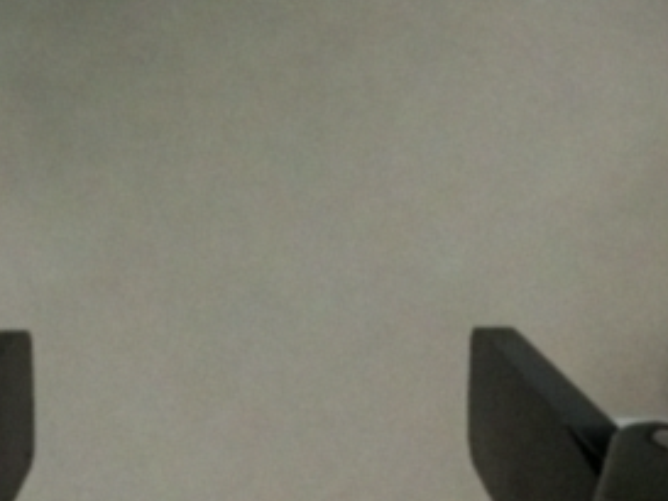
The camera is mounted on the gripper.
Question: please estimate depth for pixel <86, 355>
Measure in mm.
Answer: 204 millimetres, roughly.

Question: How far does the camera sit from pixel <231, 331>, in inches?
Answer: Roughly 8.0 inches from the viewpoint.

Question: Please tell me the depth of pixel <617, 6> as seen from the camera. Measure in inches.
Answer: Approximately 7.4 inches.

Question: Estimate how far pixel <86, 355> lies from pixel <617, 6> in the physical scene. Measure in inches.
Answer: About 6.0 inches apart.

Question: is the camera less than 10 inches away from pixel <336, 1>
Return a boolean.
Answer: True

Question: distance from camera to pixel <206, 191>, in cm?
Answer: Somewhere near 19.4 centimetres.

